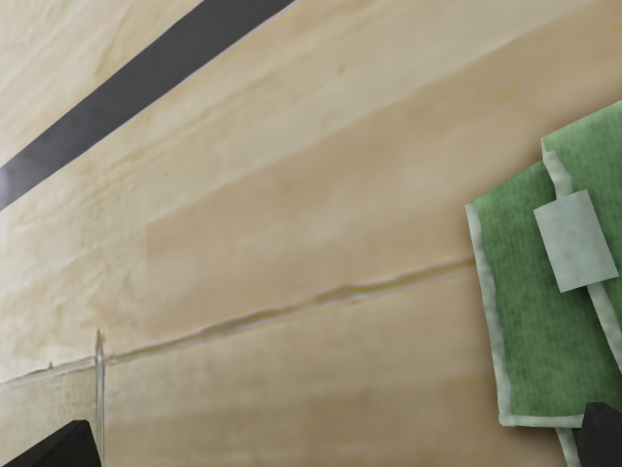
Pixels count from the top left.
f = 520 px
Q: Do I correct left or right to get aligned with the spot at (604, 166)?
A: right
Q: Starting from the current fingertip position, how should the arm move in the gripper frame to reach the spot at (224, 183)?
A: left: 0.049m, then up: 0.002m, then forward: 0.149m
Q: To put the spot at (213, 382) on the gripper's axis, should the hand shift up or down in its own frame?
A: down
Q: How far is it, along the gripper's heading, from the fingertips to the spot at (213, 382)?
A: 0.100m
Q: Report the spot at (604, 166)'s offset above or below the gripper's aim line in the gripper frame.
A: up: 0.042m
